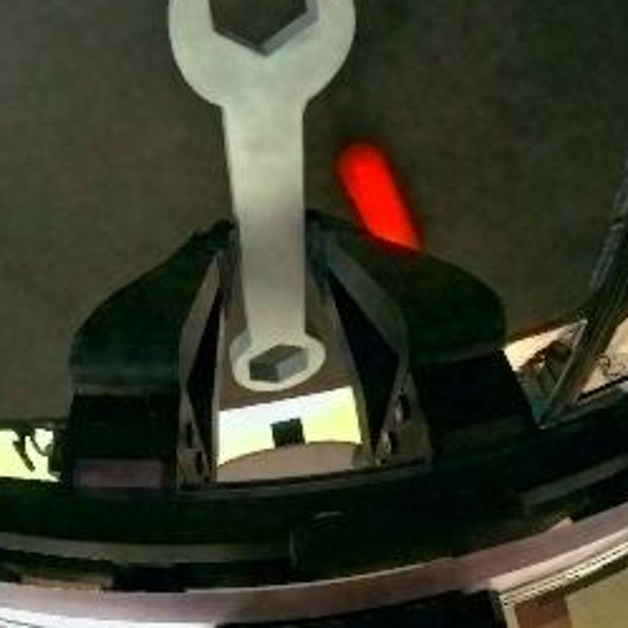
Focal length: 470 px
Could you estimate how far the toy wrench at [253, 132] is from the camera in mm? 110 mm
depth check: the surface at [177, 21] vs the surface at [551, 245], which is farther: the surface at [551, 245]
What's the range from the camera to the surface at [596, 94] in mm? 192 mm
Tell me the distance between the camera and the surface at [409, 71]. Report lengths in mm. 172 mm
